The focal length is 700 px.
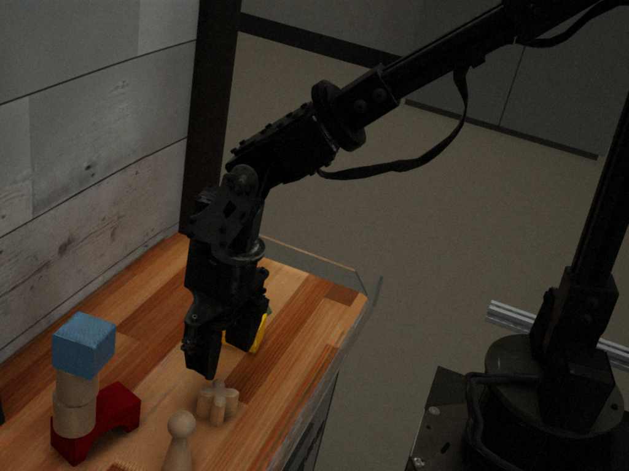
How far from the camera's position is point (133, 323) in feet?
2.175

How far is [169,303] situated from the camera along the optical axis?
699mm

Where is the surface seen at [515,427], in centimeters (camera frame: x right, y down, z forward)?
(14.3, 13.7, 49.7)

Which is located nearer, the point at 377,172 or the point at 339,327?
the point at 377,172

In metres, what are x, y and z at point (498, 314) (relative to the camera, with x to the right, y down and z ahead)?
(0.215, 0.093, 0.814)

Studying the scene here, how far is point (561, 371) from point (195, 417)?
29.2 cm

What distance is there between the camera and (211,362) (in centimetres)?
53.3

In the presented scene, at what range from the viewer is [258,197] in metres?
0.456

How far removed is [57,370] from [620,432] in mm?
415

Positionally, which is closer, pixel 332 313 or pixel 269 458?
pixel 269 458

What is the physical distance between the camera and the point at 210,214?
48.5 cm

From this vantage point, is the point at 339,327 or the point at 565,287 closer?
the point at 565,287

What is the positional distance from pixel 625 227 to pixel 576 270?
0.044 meters

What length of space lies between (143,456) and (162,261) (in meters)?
0.272

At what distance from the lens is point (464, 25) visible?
1.354 ft

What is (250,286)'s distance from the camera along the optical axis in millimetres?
538

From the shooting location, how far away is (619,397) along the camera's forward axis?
1.673ft
